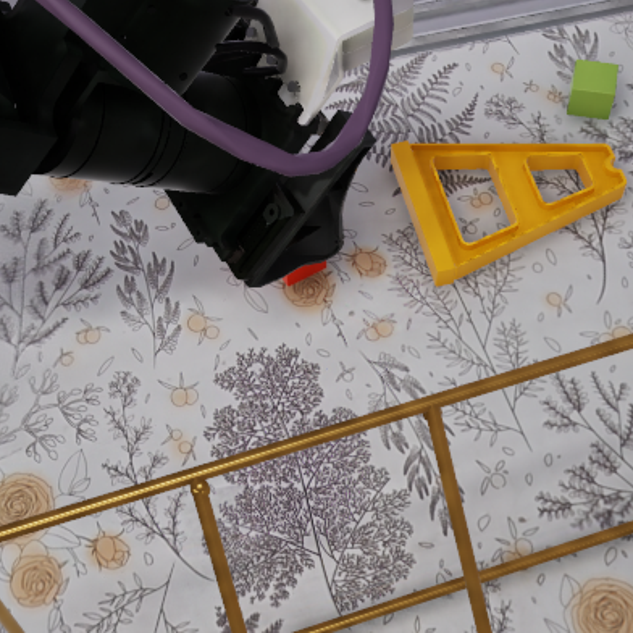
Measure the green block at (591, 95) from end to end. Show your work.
Real size ≈ 3.5 cm
Endpoints: (588, 117), (596, 61)
Size in pixels = √((596 − 588)² + (117 − 61)²) = 57 px
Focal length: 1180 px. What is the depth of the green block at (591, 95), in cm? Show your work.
Depth = focal length × real size / size in pixels = 1180 × 3.5 / 57 = 72.5 cm
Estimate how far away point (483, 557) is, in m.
0.591
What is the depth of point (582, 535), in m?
0.594
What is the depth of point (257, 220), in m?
0.576
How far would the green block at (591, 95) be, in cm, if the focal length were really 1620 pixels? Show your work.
Depth = focal length × real size / size in pixels = 1620 × 3.5 / 57 = 99.5 cm
